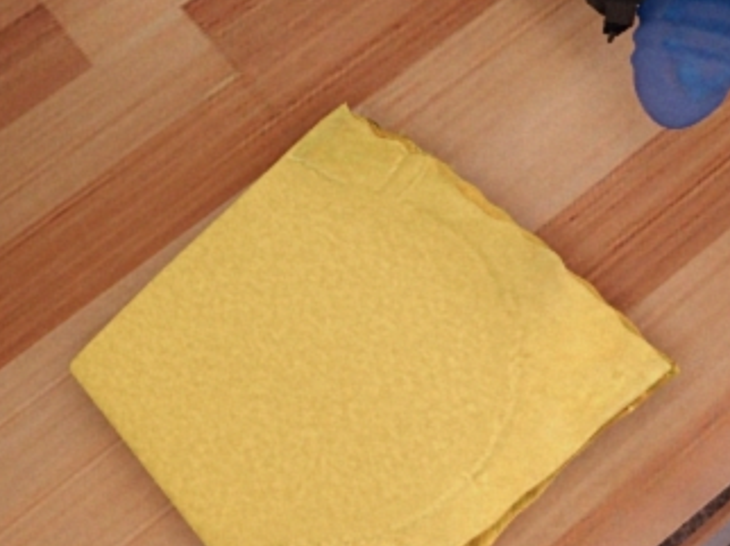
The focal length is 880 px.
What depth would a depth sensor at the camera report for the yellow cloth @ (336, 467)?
20.7cm

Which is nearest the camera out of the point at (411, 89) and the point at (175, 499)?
the point at (175, 499)

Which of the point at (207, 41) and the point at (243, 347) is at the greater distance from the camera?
the point at (207, 41)

